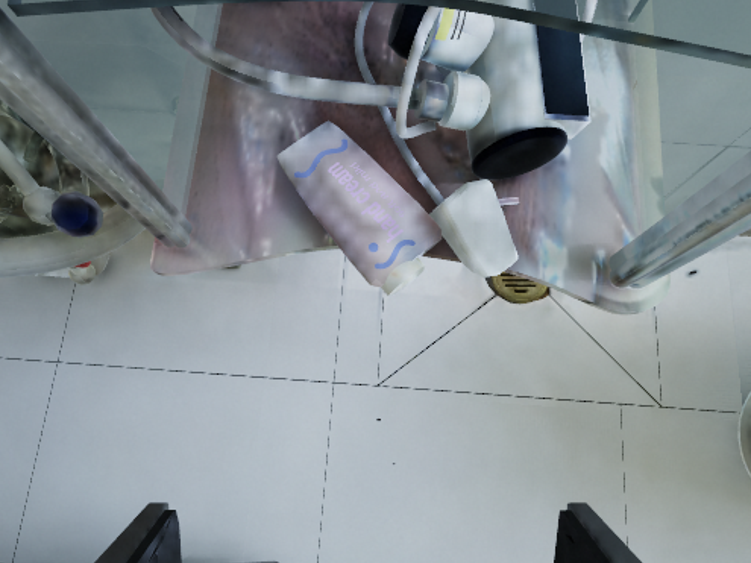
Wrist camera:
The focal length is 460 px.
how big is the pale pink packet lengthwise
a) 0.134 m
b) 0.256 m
a
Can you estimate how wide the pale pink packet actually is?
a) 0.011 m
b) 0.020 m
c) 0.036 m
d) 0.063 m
d
